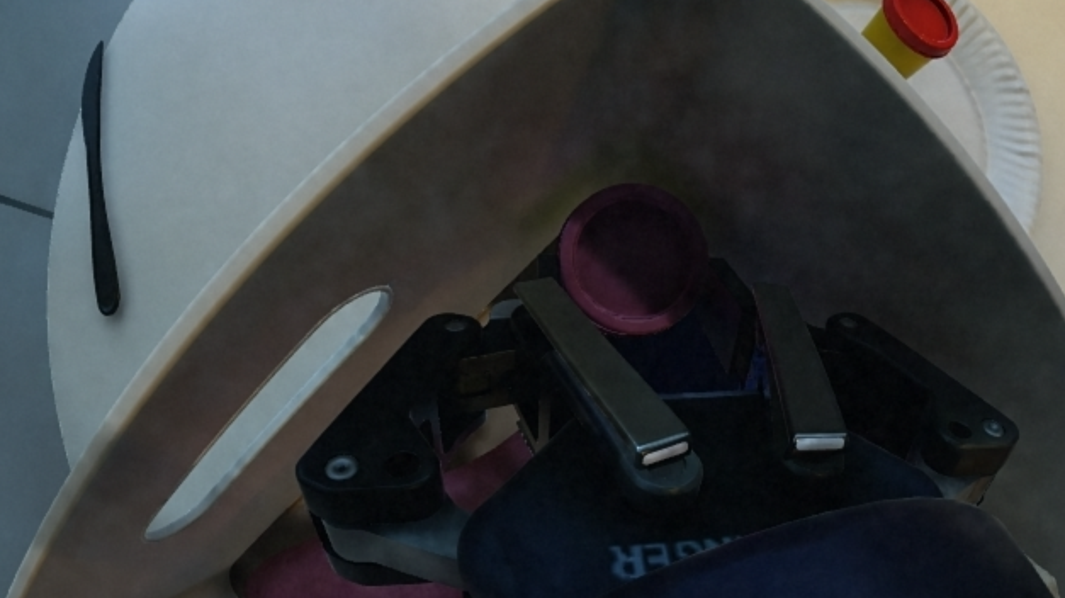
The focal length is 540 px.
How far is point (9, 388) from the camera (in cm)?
32.9
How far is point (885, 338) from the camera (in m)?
0.114
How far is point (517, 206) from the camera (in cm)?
15.1
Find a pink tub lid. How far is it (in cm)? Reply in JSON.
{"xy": [642, 235], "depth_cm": 16.6}
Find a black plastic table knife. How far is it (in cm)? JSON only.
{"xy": [90, 95], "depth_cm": 23.8}
